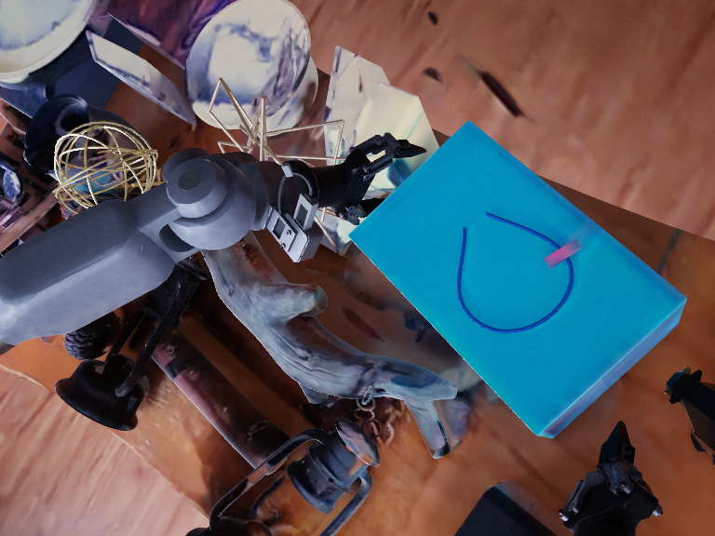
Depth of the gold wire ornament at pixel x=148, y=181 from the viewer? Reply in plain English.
About 99.5 centimetres from the camera.
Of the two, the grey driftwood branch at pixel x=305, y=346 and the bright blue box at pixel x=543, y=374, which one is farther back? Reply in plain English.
I think the grey driftwood branch.
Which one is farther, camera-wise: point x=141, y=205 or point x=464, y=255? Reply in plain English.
Point x=464, y=255 is further.
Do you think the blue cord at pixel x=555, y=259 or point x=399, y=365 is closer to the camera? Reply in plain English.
I'd say the blue cord at pixel x=555, y=259.
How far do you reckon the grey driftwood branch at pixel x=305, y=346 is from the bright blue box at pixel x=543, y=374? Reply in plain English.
I'd say 33.9 centimetres.
